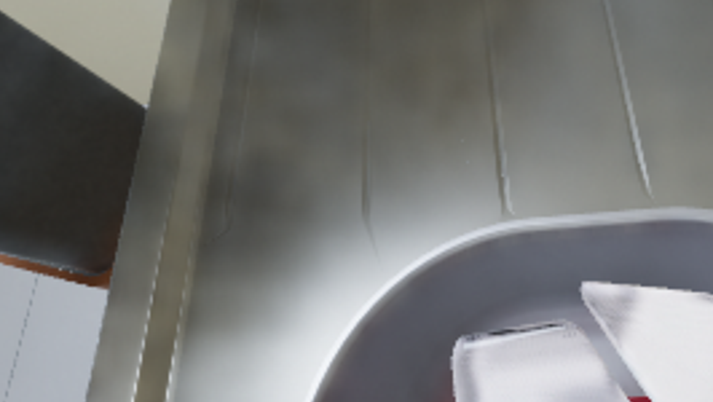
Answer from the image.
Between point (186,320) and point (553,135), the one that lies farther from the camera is point (186,320).
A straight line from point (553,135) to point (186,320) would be twenty-two centimetres long.
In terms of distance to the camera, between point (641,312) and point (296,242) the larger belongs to point (296,242).
